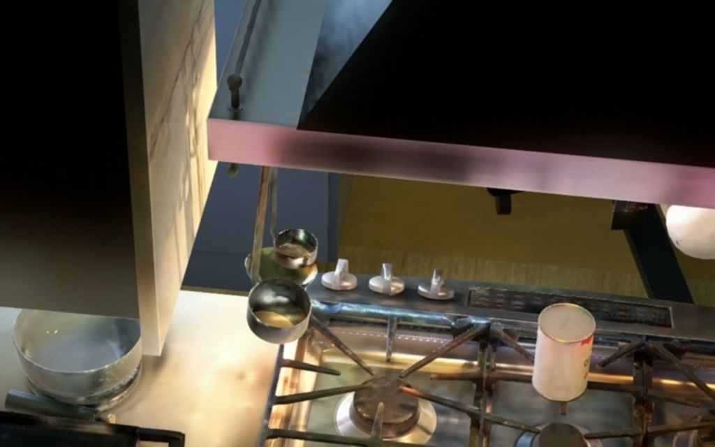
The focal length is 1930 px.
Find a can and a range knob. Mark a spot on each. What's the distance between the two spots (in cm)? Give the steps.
Can: at (574, 351), depth: about 252.5 cm
Range knob: at (385, 284), depth: about 275.9 cm
Gap in the image plane: about 25.6 cm
Depth gap = 275.9 - 252.5 = 23.4 cm
Distance = sqrt(gap in the image plane^2 + depth gap^2) = sqrt(25.6^2 + 23.4^2) = 34.7 cm
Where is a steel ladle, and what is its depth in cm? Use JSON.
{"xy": [262, 311], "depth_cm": 219.9}
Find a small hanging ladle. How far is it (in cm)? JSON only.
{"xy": [289, 251], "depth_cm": 225.8}
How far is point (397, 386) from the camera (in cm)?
265.2
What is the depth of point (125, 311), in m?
1.966
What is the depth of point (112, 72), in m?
1.773
